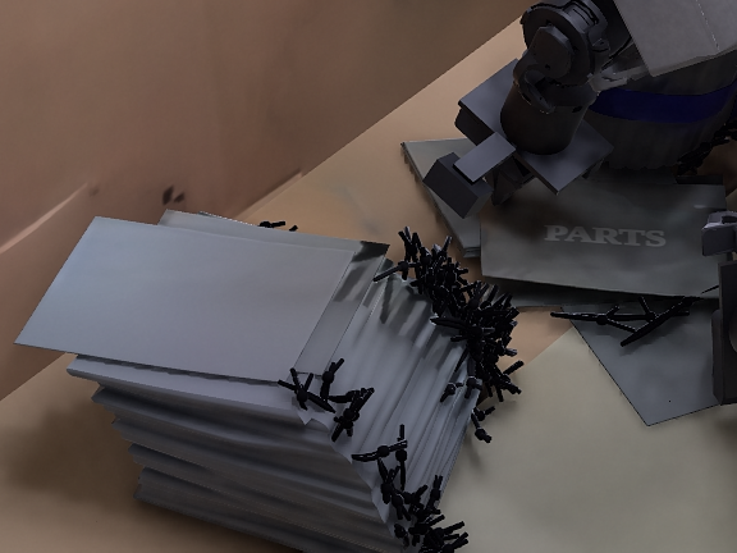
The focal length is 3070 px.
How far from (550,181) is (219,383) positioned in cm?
33.7

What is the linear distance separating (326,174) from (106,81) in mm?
282

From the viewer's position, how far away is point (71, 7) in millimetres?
2116

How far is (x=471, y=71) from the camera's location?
2.50 meters

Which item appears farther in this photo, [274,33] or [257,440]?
[274,33]

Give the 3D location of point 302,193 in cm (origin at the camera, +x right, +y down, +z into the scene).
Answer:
(-5.1, -6.4, 239.0)

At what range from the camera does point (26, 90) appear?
6.932 feet

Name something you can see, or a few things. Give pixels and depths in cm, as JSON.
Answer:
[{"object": "grey bags", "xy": [213, 443], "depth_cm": 206.5}]

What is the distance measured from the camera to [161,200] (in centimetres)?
227.9

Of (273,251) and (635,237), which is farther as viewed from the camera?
(635,237)

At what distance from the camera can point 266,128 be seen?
2346 millimetres

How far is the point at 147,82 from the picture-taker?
7.263ft

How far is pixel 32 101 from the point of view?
2.12 m

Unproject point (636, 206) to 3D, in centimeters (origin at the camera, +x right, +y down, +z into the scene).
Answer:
(20.5, -5.3, 234.9)

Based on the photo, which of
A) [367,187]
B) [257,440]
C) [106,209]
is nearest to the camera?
[257,440]

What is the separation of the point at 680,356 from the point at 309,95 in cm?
36.1

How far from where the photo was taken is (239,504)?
209.5 centimetres

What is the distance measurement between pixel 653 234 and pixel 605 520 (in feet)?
0.93
